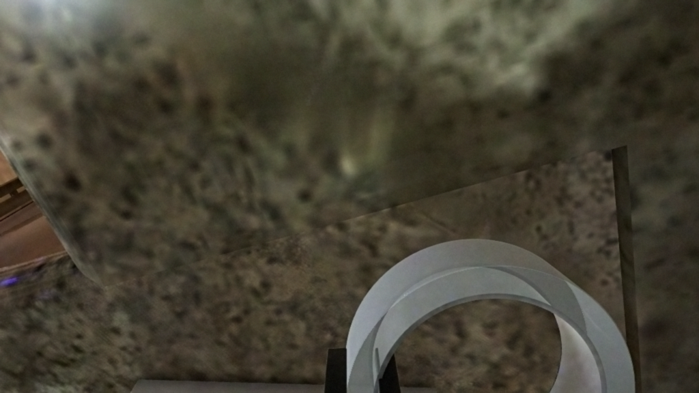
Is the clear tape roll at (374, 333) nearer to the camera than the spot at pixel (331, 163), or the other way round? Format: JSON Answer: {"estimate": "clear tape roll at (374, 333)"}
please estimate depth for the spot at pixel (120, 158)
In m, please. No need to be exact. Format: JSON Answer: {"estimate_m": 0.19}
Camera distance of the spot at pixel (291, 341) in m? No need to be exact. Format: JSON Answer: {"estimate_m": 0.23}
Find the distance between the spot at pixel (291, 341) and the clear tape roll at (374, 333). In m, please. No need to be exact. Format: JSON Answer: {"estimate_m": 0.10}
